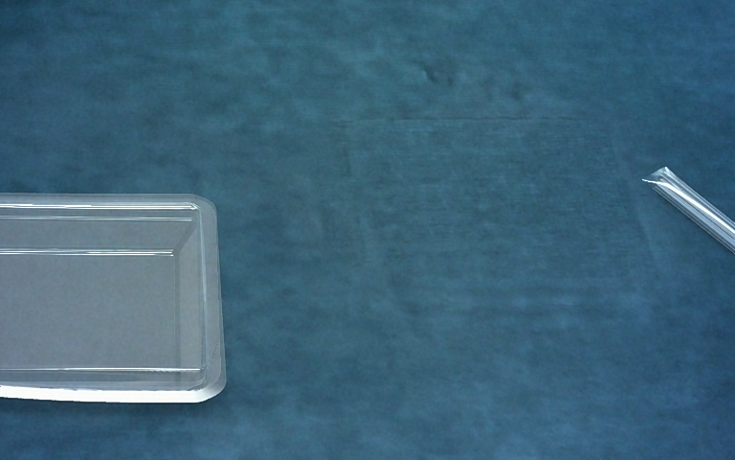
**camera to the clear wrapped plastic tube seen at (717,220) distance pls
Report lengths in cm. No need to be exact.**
89 cm.

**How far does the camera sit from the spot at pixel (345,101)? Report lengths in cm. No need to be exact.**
95 cm.

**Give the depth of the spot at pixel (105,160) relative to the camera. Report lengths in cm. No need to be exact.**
89 cm.

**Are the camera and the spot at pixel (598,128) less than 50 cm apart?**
No.

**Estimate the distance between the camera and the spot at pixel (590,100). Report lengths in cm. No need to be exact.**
97 cm.

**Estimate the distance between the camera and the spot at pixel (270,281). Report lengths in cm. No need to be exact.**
84 cm.

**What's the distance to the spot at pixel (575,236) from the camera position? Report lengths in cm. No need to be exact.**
89 cm.

